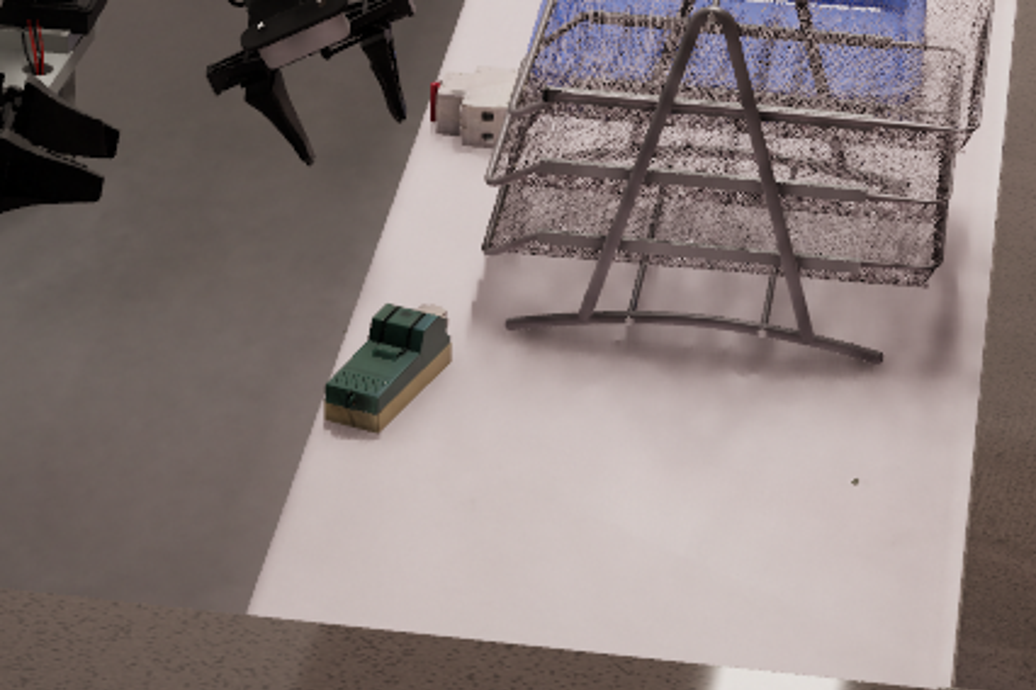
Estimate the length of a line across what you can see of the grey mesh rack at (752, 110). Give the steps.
Real size ≈ 33.9 cm
Opposite edges: (496, 141), (952, 183)
Apparent size = √((952 - 496)² + (183 - 141)²) = 458 px
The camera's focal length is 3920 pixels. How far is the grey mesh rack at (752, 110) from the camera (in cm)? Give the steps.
Distance = focal length · real size / apparent size = 3920 · 33.9 / 458 = 290.1 cm
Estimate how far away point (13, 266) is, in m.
4.519
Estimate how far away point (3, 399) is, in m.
4.253
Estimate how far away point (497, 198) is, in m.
2.948
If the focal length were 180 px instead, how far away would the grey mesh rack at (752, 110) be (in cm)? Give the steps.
Distance = focal length · real size / apparent size = 180 · 33.9 / 458 = 13.3 cm
